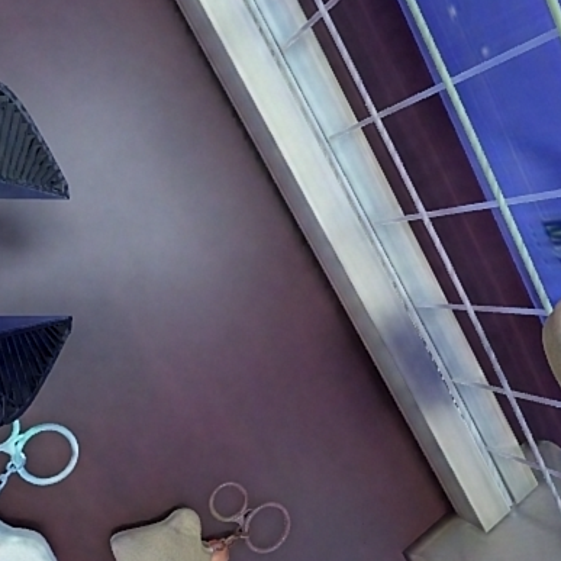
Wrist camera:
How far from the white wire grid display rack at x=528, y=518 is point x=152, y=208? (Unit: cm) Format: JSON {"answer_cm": 27.7}
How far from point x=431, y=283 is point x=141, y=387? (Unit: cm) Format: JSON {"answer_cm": 16.9}
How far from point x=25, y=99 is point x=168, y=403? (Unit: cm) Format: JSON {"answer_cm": 16.7}
